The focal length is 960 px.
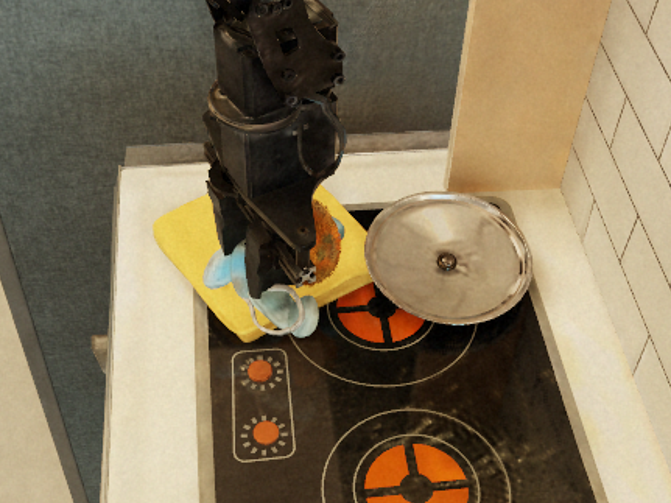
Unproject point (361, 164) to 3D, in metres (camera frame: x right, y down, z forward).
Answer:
(0.017, -0.056, 0.624)

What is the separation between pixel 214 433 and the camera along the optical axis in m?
0.481

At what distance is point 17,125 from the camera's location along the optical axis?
76.3 cm

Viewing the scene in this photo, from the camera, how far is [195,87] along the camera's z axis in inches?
29.86

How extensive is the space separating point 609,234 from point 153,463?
276 mm

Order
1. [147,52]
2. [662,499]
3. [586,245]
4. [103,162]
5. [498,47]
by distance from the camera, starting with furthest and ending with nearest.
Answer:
1. [103,162]
2. [147,52]
3. [586,245]
4. [498,47]
5. [662,499]

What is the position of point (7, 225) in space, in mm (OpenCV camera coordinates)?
(-281, -22, 830)

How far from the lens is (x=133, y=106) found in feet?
2.505

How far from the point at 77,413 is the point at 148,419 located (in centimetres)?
56.1

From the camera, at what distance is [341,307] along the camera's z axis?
53.8cm

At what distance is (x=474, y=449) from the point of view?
47.8 cm

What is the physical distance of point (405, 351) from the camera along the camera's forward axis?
518 mm

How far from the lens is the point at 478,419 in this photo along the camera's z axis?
490mm

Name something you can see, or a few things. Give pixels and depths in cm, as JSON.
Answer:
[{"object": "silver pot lid", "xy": [446, 281], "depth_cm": 54.1}, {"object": "plush toy", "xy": [277, 312], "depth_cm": 47.9}]

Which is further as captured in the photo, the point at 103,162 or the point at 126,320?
the point at 103,162

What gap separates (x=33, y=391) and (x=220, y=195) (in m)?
0.937

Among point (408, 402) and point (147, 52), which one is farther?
point (147, 52)

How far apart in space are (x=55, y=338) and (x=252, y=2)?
65.1 centimetres
